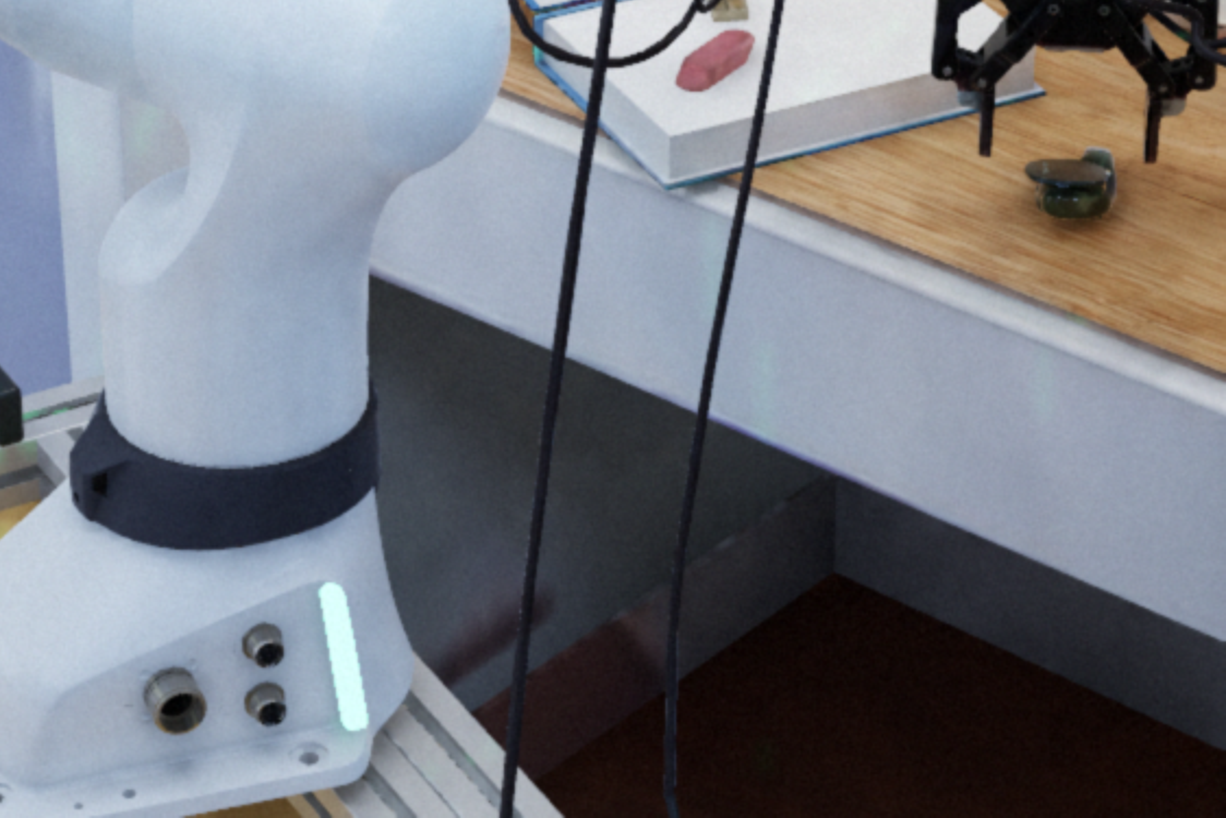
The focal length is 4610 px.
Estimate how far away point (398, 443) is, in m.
2.966
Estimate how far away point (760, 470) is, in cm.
331.5
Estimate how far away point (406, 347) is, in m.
2.939
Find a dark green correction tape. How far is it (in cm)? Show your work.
Position in the image: (1072, 186)
Edge pixels: (1034, 197), (1116, 177)
Span in pixels = √((1116 - 1034)² + (197 - 177)²) = 84 px
True span ≈ 4.5 cm
Depth = focal length · true span / span in pixels = 4610 · 4.5 / 84 = 247.0 cm
